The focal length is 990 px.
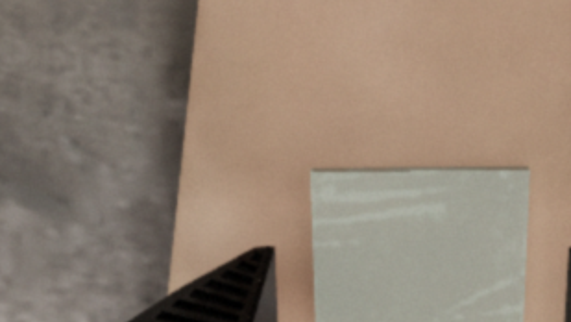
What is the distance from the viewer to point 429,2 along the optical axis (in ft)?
0.70

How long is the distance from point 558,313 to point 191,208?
9.2 centimetres

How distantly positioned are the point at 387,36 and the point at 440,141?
1.08 inches

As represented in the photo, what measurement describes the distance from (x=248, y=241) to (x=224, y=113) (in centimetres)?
3.2

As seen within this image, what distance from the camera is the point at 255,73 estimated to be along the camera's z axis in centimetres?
22.2

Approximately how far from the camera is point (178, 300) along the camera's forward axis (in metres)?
0.19

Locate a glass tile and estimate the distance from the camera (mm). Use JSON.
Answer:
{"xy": [385, 289], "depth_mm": 235}

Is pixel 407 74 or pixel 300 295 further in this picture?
pixel 300 295

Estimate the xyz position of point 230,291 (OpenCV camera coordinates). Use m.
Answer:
(-0.011, 0.026, 0.198)

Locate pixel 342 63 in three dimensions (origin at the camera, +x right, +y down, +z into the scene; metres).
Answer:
(0.013, -0.022, 0.219)

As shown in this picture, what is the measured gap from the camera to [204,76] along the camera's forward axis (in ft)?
0.73

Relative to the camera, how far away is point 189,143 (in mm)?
229

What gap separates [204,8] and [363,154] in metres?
0.05

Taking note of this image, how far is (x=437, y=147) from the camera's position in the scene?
22.4 cm

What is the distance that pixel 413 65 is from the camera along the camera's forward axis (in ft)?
0.71

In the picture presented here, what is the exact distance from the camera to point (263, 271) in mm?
203
